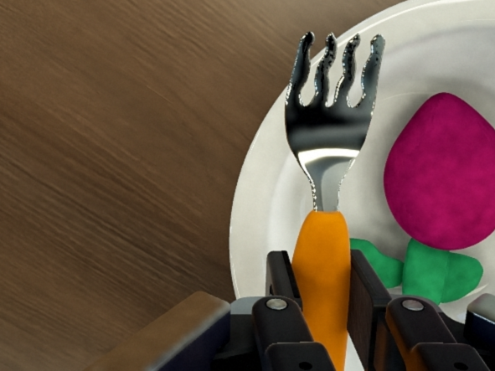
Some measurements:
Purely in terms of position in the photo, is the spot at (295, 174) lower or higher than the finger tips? higher
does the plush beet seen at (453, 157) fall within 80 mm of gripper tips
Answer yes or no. no
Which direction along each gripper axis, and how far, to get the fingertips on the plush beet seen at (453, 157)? 76 mm to the right / 24 mm up / 71 mm forward
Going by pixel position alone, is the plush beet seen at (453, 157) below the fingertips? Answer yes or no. no
